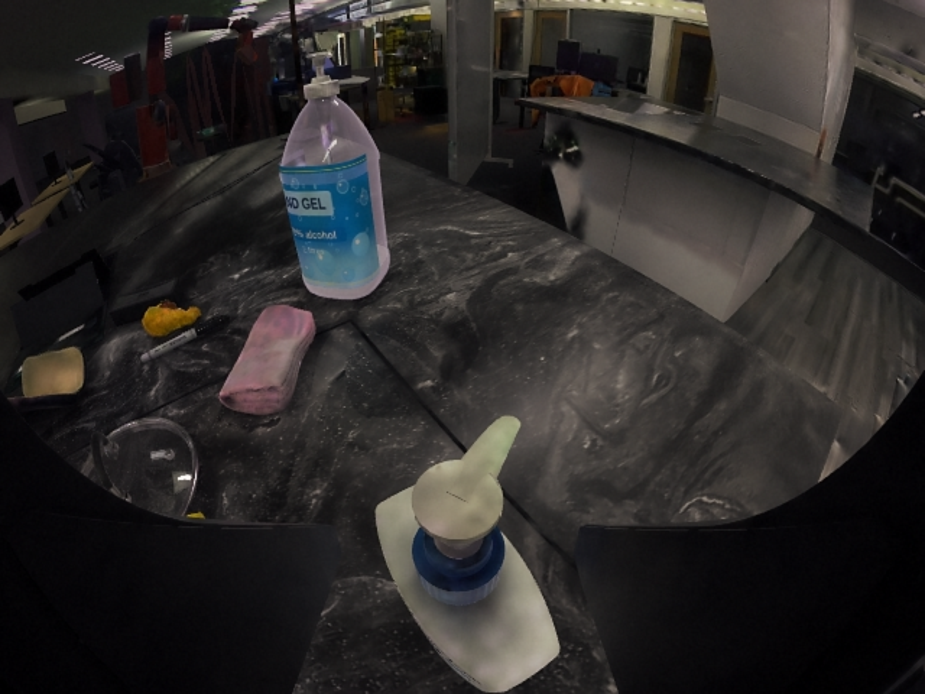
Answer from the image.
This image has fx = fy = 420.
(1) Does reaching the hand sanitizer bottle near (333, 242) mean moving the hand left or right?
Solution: I'm going with left.
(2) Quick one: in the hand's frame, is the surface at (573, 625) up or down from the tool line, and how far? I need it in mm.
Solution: For the arm to point straight at the surface at (573, 625), its up/down shift in the gripper frame is 175 mm down.
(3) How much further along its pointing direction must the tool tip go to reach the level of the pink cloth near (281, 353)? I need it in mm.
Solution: That'd be 299 mm.
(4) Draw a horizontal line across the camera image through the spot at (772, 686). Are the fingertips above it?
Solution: Yes.
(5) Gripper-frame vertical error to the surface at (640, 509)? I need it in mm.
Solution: The up/down offset of the surface at (640, 509) from the tool axis, in gripper coordinates, is 142 mm down.
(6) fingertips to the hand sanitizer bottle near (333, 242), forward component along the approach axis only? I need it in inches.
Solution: Approximately 15.2 in.
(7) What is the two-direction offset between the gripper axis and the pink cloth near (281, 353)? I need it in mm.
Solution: Move 186 mm left and 57 mm down.
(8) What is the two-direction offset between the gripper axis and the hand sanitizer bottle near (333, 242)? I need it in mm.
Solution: Move the gripper 147 mm left and 47 mm up.
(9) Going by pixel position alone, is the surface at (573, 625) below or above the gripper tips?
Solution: The surface at (573, 625) appears below the gripper tips in the camera image.
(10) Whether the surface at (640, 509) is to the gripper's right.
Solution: Yes.
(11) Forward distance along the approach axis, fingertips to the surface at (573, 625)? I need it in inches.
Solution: 3.1 in along the approach axis.
